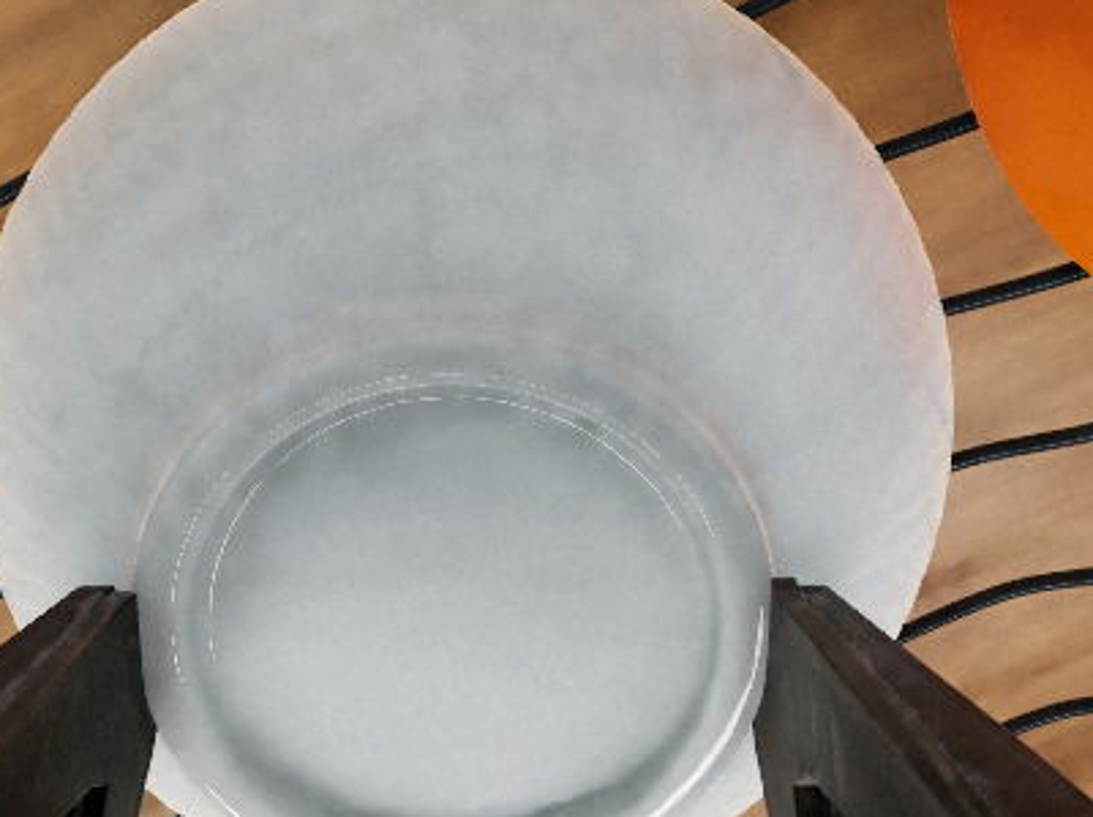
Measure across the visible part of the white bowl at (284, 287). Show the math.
Real size ≈ 8.2 cm
Opposite edges: (142, 661), (844, 111)
Size in the image = √((844 − 142)² + (661 − 111)²) = 892 px
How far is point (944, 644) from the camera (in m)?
0.214
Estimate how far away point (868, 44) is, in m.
0.181
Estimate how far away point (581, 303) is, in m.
0.089
